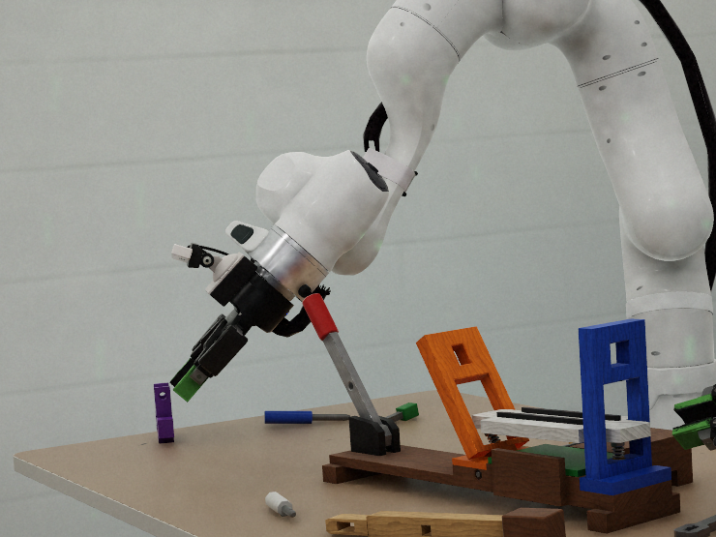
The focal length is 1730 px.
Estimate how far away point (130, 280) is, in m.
3.24
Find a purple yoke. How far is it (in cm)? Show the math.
Position in the image: (163, 416)
Edges: (161, 383), (166, 443)
Apparent size = √((166 - 161)² + (443 - 383)²) = 60 px
Physical size ≈ 7.4 cm
Distance from the camera = focal length × physical size / apparent size = 1730 × 7.4 / 60 = 213.4 cm
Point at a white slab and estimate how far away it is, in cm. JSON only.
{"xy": [529, 419], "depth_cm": 155.8}
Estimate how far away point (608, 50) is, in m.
2.18
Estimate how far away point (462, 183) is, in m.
3.57
